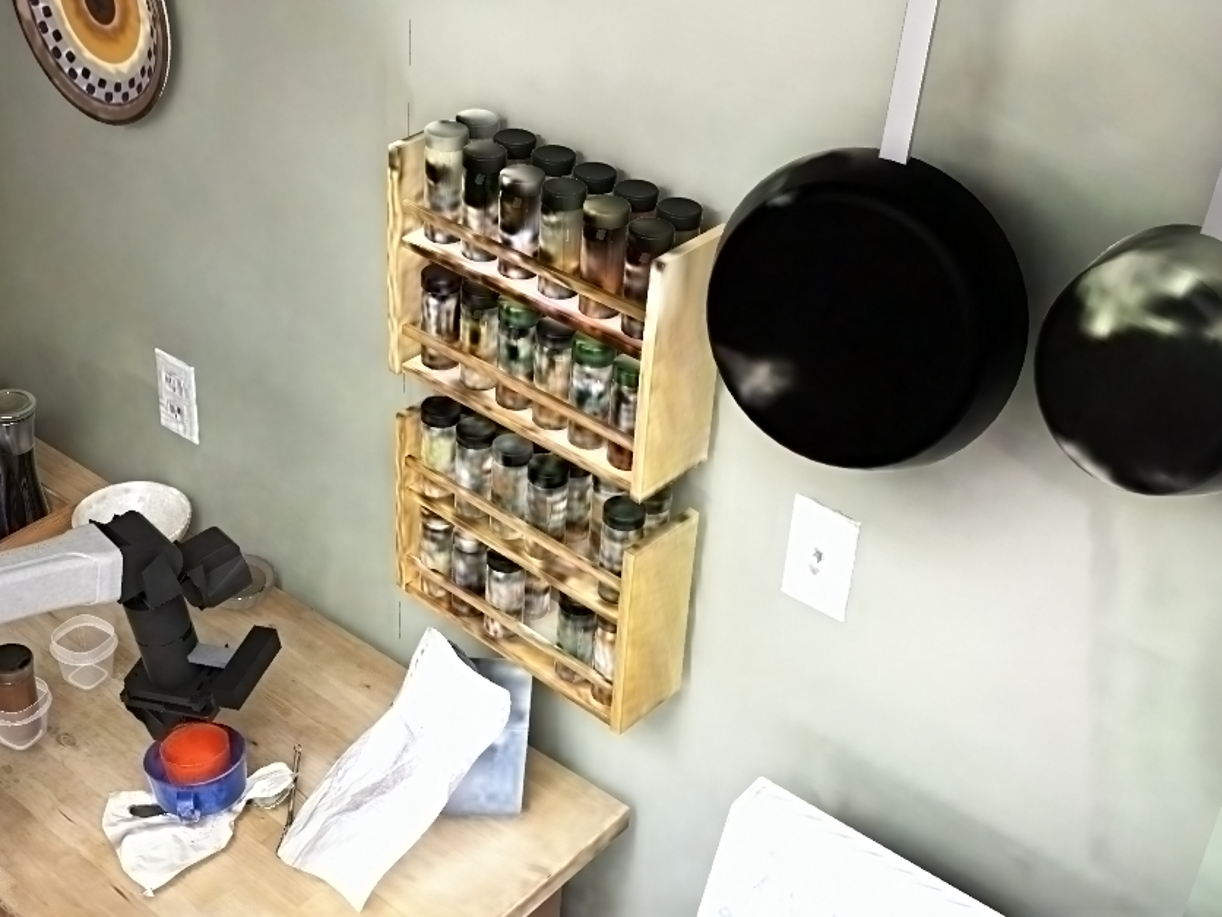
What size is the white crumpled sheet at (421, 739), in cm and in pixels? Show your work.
Actual span ≈ 26.1 cm
Edge pixels: (324, 878), (474, 665)
Span in the image = √((474 - 324)² + (878 - 665)²) = 261 px
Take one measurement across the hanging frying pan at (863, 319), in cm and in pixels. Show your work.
Actual span ≈ 21.4 cm
Edge pixels: (709, 279), (983, 206)
Span in the image = √((983 - 709)² + (279 - 206)²) = 284 px
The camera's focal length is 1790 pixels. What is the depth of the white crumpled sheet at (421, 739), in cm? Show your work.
Depth = focal length × actual span / span in the image = 1790 × 26.1 / 261 = 179.0 cm
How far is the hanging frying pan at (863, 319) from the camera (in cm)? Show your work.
Depth = focal length × actual span / span in the image = 1790 × 21.4 / 284 = 134.9 cm
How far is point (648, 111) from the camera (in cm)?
156.6
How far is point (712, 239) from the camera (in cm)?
151.6
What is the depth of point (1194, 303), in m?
1.114
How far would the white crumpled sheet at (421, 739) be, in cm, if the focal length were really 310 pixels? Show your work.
Depth = focal length × actual span / span in the image = 310 × 26.1 / 261 = 31.0 cm
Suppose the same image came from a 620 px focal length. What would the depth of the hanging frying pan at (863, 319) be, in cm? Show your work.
Depth = focal length × actual span / span in the image = 620 × 21.4 / 284 = 46.7 cm
